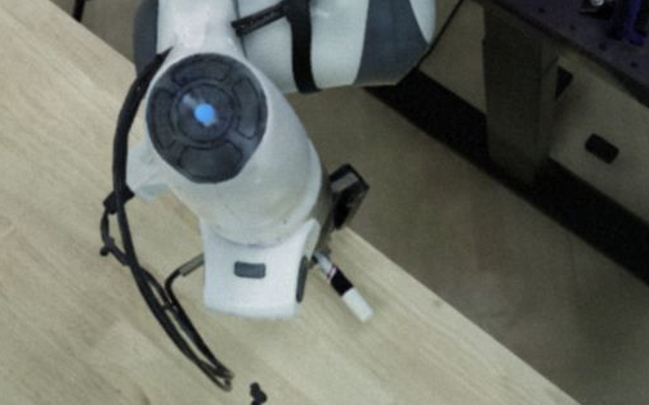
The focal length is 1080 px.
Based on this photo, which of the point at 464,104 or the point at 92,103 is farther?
the point at 464,104

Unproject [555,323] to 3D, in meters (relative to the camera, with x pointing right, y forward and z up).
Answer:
(0.342, 1.593, -0.179)

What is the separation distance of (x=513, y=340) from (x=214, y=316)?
0.749 metres

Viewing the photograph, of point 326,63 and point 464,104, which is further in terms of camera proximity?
point 464,104

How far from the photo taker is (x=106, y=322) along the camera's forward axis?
97.1 cm

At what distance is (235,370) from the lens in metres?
0.940

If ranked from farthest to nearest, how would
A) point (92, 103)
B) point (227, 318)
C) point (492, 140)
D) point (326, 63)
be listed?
point (492, 140), point (92, 103), point (227, 318), point (326, 63)

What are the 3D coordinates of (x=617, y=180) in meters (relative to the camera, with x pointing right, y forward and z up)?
(0.446, 1.639, 0.033)

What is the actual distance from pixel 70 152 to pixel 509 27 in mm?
475

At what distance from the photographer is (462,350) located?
91.4 centimetres

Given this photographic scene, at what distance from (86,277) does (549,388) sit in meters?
0.423

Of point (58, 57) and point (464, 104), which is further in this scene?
point (464, 104)

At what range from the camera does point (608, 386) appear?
1556 millimetres

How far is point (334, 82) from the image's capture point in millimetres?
665

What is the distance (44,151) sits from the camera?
40.52 inches

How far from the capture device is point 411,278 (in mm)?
939

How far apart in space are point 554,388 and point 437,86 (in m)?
0.865

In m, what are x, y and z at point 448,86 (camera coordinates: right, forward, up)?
(0.199, 1.724, 0.185)

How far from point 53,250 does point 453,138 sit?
815 millimetres

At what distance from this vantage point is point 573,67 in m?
1.700

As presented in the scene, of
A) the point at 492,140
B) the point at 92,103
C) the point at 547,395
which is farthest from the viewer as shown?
the point at 492,140

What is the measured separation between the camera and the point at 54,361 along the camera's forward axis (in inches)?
38.13

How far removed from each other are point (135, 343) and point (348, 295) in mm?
203
